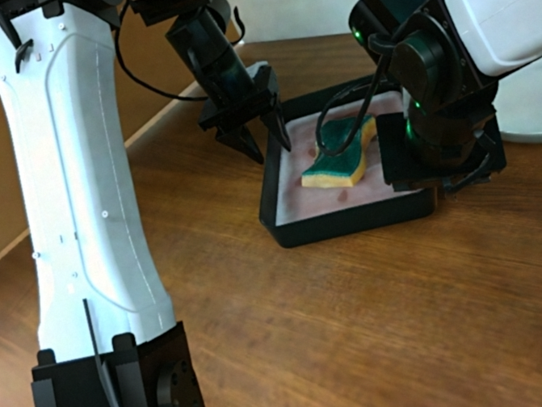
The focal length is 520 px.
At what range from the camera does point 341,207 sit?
56.0 cm

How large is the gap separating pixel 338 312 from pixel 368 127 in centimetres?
25.9

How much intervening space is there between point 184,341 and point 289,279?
21.2cm

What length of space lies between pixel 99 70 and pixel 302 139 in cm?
41.0

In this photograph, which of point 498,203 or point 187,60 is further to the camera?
point 187,60

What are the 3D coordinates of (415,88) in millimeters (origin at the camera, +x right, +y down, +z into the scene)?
(87, -70, 308)

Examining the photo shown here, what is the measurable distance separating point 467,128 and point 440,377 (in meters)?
0.185

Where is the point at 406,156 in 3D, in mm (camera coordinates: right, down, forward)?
(119, -42, 450)

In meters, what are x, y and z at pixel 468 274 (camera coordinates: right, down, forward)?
(0.171, 0.061, 0.450)

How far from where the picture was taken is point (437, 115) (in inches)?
13.64

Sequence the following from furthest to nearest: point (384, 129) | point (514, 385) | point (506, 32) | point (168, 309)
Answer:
1. point (384, 129)
2. point (514, 385)
3. point (168, 309)
4. point (506, 32)

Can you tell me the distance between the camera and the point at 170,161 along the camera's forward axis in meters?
0.814

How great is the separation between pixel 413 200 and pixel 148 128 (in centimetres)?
59.0

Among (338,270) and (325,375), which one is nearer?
(325,375)

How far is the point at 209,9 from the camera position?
606 millimetres

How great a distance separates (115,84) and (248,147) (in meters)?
0.362

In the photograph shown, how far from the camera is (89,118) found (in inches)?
11.70

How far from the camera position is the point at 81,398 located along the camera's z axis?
28.3 cm

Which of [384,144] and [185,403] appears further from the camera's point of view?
[384,144]

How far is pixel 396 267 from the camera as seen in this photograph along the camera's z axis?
486 millimetres

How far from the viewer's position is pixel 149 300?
0.299 meters

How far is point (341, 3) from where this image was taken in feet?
2.992

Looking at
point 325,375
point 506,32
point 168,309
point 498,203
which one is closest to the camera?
point 506,32
